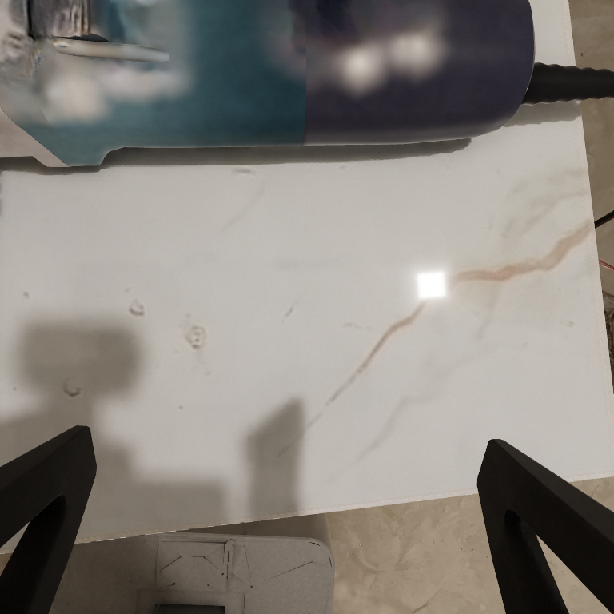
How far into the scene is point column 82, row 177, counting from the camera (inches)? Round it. 9 inches
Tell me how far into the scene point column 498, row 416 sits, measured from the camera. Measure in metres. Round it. 0.24 metres
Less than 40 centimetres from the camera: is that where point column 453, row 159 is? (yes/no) yes
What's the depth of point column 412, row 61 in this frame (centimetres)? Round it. 18 centimetres
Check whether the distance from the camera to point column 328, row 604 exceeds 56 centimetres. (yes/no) yes
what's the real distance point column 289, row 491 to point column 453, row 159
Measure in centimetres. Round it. 18 centimetres
